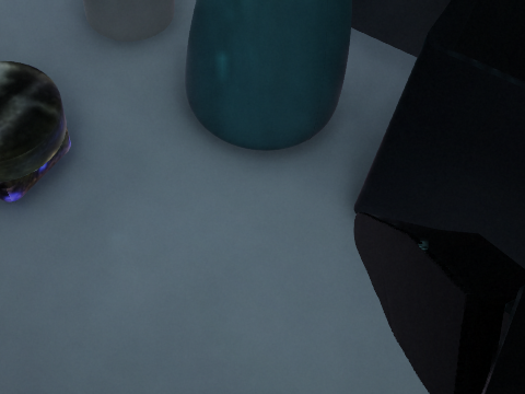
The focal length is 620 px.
Q: Using the camera on the wrist, should the hand be nudged up or down to point right at point (271, 8)? Tell me briefly.
A: Up, in its own frame.
Q: Using the camera on the wrist, should the hand be nudged up or down to point right at point (444, 92)? Tell me briefly.
A: Up, in its own frame.
Q: The small jar within 20 centimeters of the fingers' ends?
A: Yes
